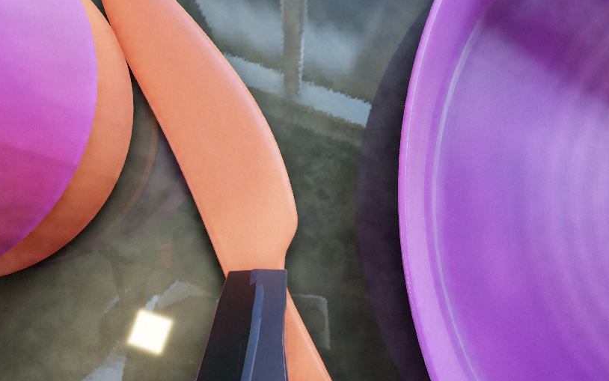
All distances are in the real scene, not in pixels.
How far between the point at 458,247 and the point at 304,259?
3.4 cm

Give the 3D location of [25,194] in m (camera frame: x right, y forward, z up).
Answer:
(-0.045, 0.064, -0.001)

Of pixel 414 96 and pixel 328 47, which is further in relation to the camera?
pixel 328 47

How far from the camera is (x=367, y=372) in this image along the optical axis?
0.296 ft

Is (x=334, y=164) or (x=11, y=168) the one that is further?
(x=334, y=164)

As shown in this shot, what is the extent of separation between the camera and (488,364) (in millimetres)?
88

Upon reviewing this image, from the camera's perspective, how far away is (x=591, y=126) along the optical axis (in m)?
0.093

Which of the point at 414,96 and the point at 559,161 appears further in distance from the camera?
the point at 559,161

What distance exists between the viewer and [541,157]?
3.63 inches

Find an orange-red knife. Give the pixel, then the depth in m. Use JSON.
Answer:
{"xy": [151, 37], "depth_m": 0.092}

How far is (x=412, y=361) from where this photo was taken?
3.57 inches

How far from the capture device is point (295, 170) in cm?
9.3

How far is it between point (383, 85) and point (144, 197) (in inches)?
2.38

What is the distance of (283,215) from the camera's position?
8.9cm

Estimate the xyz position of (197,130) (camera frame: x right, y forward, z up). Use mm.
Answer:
(-24, 90, 13)

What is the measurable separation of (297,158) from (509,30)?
5.5 cm

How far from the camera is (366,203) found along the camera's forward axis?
9.3 cm

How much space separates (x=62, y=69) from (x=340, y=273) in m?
0.066
